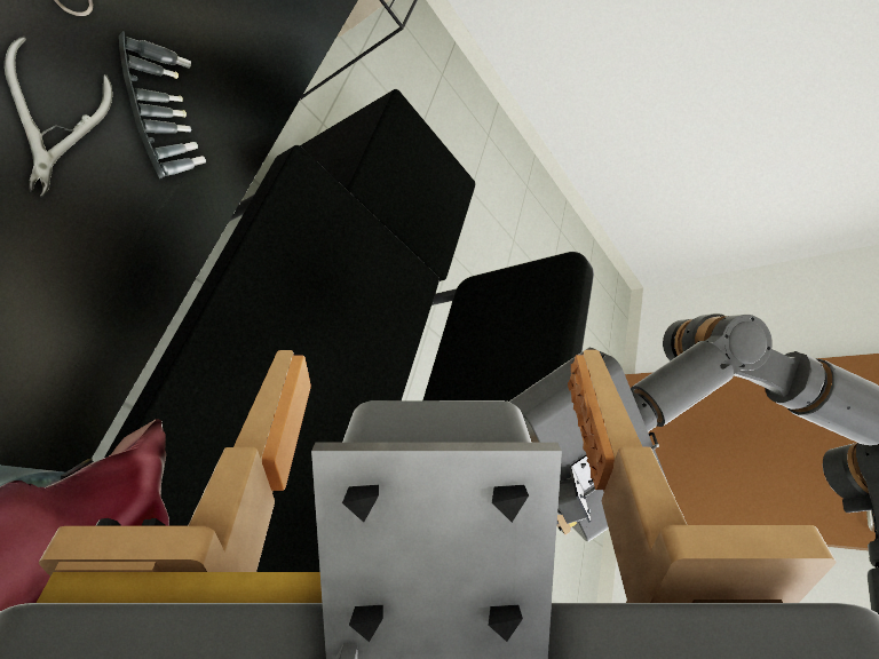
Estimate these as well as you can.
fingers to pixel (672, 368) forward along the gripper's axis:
24 cm
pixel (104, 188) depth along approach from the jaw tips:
29 cm
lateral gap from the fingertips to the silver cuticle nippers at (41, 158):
left 29 cm
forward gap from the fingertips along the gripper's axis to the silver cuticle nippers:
28 cm
